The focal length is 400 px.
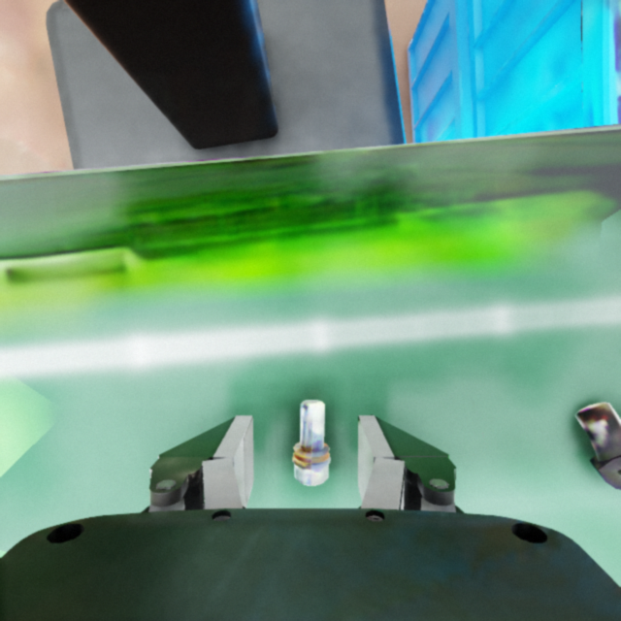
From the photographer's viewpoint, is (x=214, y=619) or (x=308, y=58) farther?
(x=308, y=58)

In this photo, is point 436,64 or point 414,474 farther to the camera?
point 436,64

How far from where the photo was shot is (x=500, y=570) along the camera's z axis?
51mm

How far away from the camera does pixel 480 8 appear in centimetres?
56.5

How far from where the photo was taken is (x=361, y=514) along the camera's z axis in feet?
0.208

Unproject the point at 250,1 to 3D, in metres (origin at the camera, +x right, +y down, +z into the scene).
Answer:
(-0.054, -0.282, 0.364)

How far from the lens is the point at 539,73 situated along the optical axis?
1.433ft

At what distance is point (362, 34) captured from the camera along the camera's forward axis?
0.651 meters

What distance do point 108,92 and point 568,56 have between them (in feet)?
2.142

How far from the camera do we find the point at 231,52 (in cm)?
41.4

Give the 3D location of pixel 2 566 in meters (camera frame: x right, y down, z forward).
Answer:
(-0.040, 0.033, 0.052)

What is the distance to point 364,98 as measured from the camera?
2.158 feet

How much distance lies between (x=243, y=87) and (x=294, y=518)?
1.733 ft

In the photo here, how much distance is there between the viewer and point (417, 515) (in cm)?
6.3

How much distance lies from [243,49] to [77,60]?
1.383 ft

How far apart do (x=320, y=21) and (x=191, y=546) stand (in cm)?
77.9

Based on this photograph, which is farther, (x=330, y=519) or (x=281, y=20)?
(x=281, y=20)
